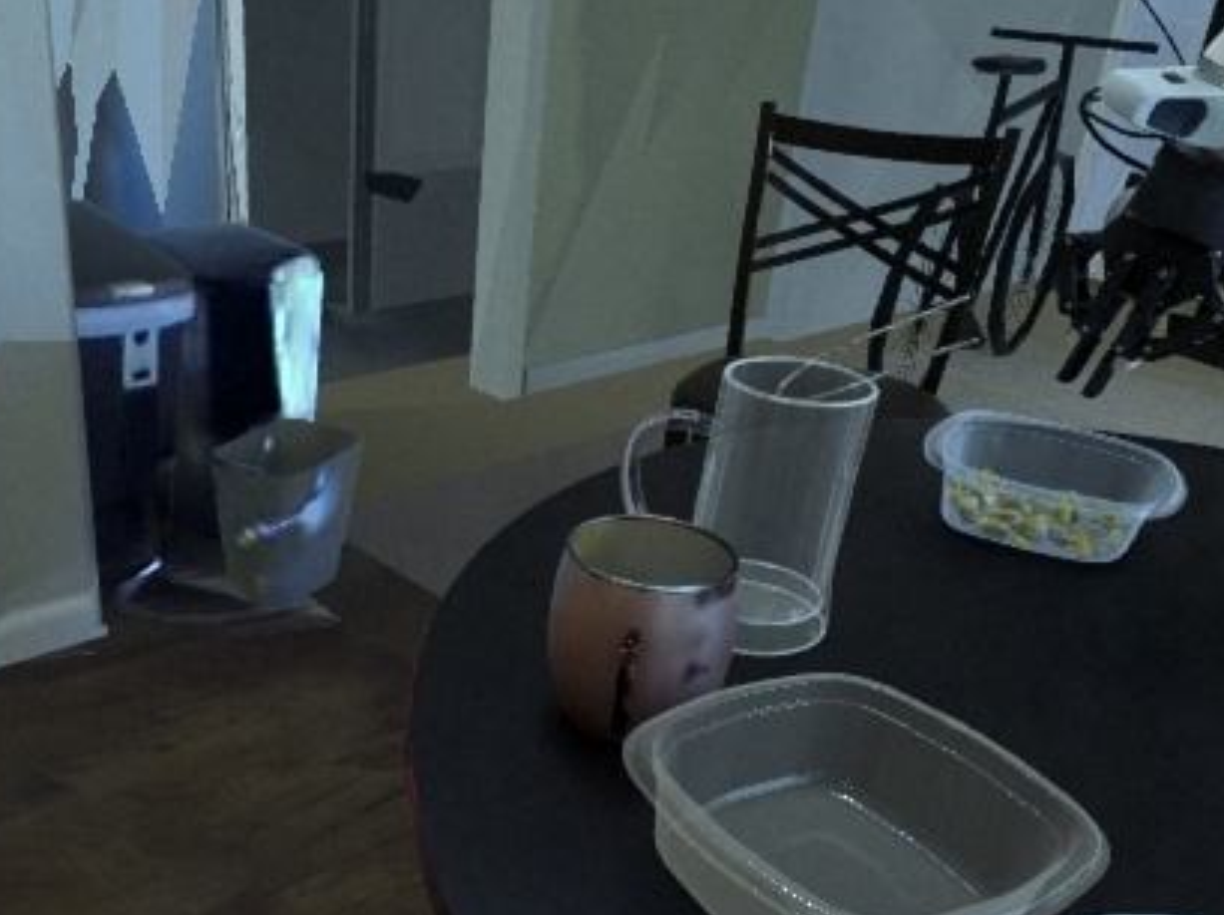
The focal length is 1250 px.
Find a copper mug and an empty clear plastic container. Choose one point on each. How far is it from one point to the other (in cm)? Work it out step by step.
Copper mug: at (614, 593), depth ≈ 60.5 cm
Empty clear plastic container: at (836, 799), depth ≈ 62.1 cm
Gap in the image plane ≈ 15.2 cm
Depth gap = 62.1 - 60.5 = 1.6 cm
Total distance = √(gap in the image plane² + depth gap²) = √(15.2² + 1.6²) = 15.3 cm
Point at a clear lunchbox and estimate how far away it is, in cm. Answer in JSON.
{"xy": [1099, 515], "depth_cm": 85.8}
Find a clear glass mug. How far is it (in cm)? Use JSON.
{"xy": [806, 476], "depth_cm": 69.7}
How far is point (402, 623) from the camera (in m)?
2.272
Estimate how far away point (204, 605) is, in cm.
229.4
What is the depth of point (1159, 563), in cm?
89.4
